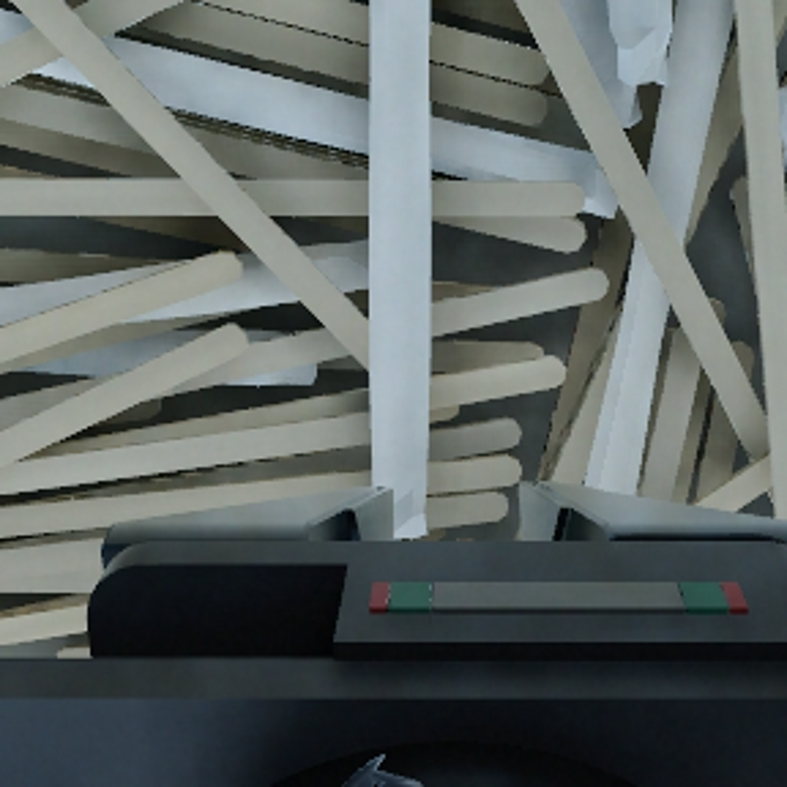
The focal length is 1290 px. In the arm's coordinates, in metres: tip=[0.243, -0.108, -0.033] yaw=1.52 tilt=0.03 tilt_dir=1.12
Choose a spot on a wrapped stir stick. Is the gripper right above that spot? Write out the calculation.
Wrapped stir stick: pixel (394, 184)
Going straight down, the gripper lands at: (457, 457)
Gap right in the picture ≈ -0.010 m
Gap up in the picture ≈ 0.053 m
Picture right, in the arm's axes = (cos(yaw), sin(yaw)) = (cos(1.52), sin(1.52)) = (0.051, 0.999)
Picture up, in the arm's axes = (-sin(yaw), cos(yaw)) = (-0.999, 0.051)
Move = gap right × picture right + gap up × picture up = -0.010 × (0.051, 0.999) + 0.053 × (-0.999, 0.051) = (-0.053, -0.007) m
Goal = tip + move = (0.243, -0.108) + (-0.053, -0.007) = (0.190, -0.115) m
Length of the move = √((-0.053)² + (-0.007)²) = 0.053 m
Lined up (within 0.02 m)? 0.053 ≥ 0.02, so no
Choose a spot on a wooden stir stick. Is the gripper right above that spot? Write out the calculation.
Wooden stir stick: pixel (640, 211)
Going straight down, the gripper lands at: (457, 457)
Gap right in the picture ≈ 0.031 m
Gap up in the picture ≈ 0.048 m
Picture right, in the arm's axes = (cos(yaw), sin(yaw)) = (cos(1.52), sin(1.52)) = (0.051, 0.999)
Picture up, in the arm's axes = (-sin(yaw), cos(yaw)) = (-0.999, 0.051)
Move = gap right × picture right + gap up × picture up = 0.031 × (0.051, 0.999) + 0.048 × (-0.999, 0.051) = (-0.046, 0.033) m
Goal = tip + move = (0.243, -0.108) + (-0.046, 0.033) = (0.197, -0.075) m
Length of the move = √((-0.046)² + 0.033²) = 0.057 m
Lined up (within 0.02 m)? 0.057 ≥ 0.02, so no
